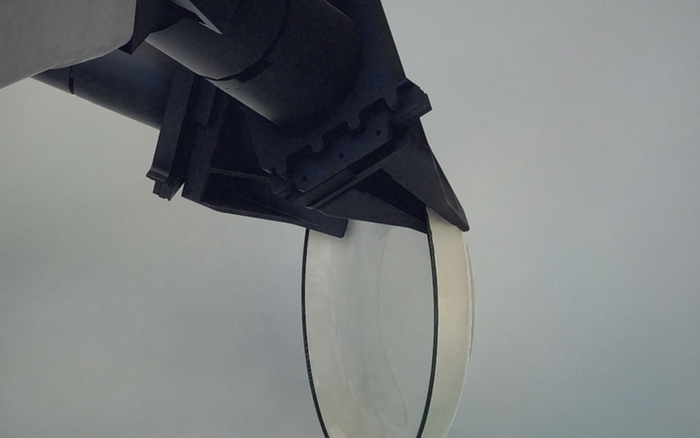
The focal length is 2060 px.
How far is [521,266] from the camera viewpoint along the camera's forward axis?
1.317 metres

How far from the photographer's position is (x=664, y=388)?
1.236 meters

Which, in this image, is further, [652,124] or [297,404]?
[652,124]

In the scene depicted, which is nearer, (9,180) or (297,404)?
(297,404)

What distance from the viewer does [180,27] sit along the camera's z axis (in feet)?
2.680

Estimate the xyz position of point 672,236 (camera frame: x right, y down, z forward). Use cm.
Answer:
(21.2, 1.1, 135.2)

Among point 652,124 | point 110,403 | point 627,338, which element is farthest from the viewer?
point 652,124

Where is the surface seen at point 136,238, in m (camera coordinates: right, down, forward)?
(-0.136, 0.012, 1.311)

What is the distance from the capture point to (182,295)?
1.271 metres

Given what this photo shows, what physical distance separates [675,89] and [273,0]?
69.9 cm

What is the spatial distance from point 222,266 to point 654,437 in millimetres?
292

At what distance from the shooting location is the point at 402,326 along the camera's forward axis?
1.029 meters

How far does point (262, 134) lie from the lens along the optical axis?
0.909 metres

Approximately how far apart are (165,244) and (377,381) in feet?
0.945

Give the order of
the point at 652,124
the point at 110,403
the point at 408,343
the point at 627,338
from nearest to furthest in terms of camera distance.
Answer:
1. the point at 408,343
2. the point at 110,403
3. the point at 627,338
4. the point at 652,124

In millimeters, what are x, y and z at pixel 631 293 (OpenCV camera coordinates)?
(179, 47, 1304)

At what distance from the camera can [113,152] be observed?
54.33 inches

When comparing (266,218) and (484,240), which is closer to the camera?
(266,218)

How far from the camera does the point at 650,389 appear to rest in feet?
4.049

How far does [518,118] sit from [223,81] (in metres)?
0.611

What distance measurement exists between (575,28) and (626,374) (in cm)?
38.1

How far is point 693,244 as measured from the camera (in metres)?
1.347

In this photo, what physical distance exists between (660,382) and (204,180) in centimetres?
33.8
